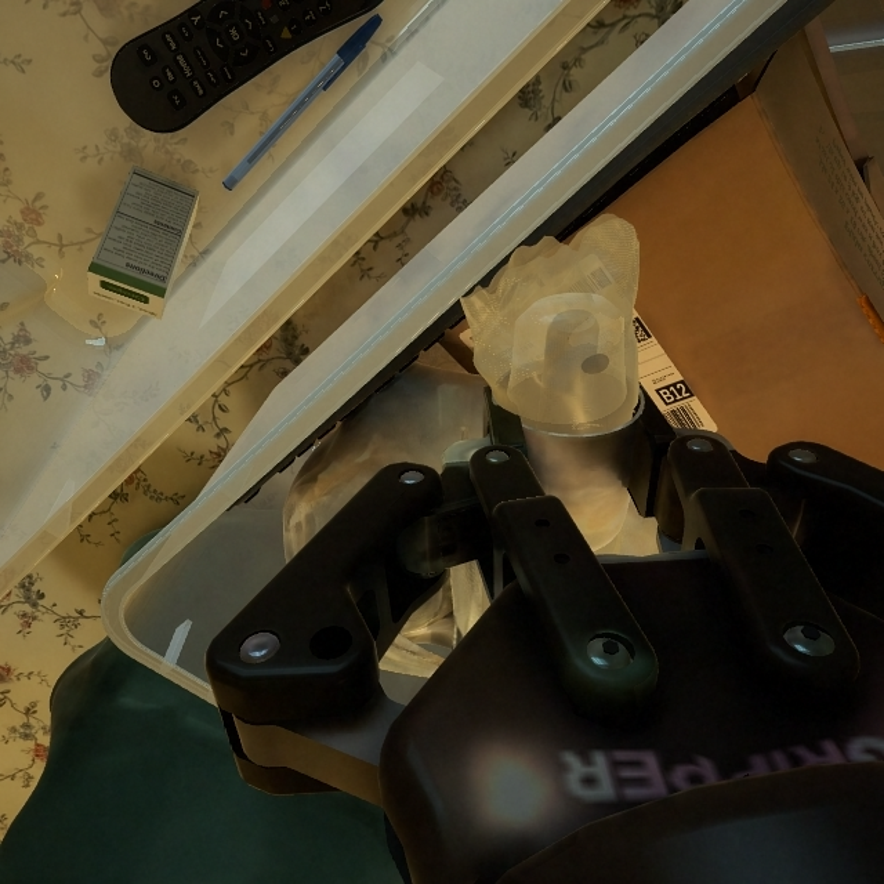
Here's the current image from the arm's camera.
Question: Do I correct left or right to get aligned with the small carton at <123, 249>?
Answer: My answer: left.

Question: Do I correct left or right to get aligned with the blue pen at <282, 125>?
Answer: My answer: left.

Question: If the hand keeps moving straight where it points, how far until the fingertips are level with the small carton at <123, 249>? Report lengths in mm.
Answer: Around 246 mm to go.

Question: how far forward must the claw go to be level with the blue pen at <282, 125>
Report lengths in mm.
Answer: The blue pen at <282, 125> is 317 mm ahead.

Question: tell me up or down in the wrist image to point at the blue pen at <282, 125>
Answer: Up in the wrist-cam view.

